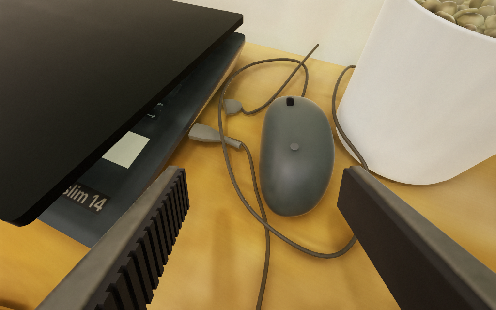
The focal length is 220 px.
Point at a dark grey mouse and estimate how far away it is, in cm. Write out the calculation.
Position in the image: (302, 162)
Endpoints: (259, 156), (334, 156)
Span in pixels = 334 − 259 = 75 px
Physical span ≈ 5.4 cm
Distance from the camera = focal length × physical span ÷ span in pixels = 220 × 5.4 ÷ 75 = 15.8 cm
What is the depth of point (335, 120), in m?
0.17
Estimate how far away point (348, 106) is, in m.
0.16
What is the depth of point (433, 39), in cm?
9.4
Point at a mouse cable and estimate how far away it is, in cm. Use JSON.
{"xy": [333, 254], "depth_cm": 13.6}
